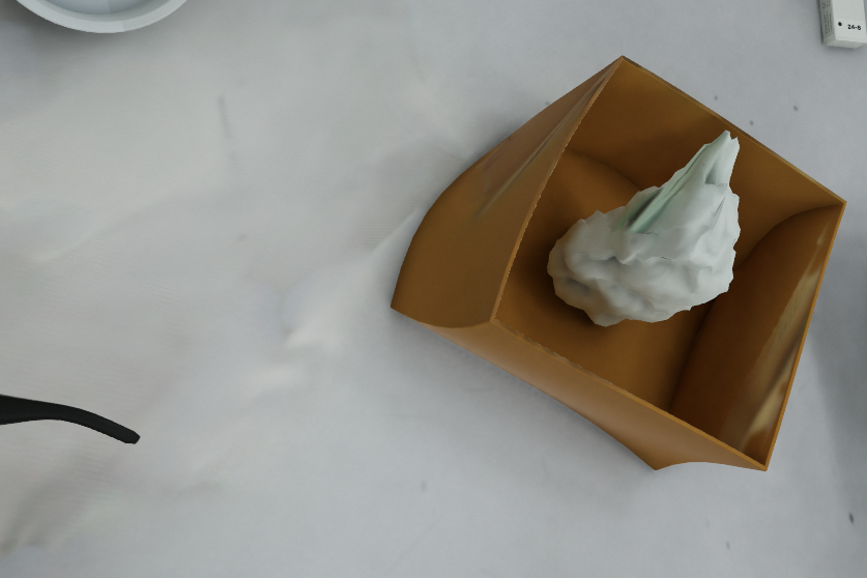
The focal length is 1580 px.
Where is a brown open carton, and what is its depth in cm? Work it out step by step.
Pixel: (639, 217)
Edge pixels: (475, 161), (799, 361)
Span in the image = sqrt((799 - 475)**2 + (361 - 161)**2) = 381 px
Real span ~ 27.9 cm
Distance from the camera = focal length * real span / span in the image = 1580 * 27.9 / 381 = 115.7 cm
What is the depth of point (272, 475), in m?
1.101
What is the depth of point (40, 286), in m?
1.061
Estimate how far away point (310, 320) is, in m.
1.138
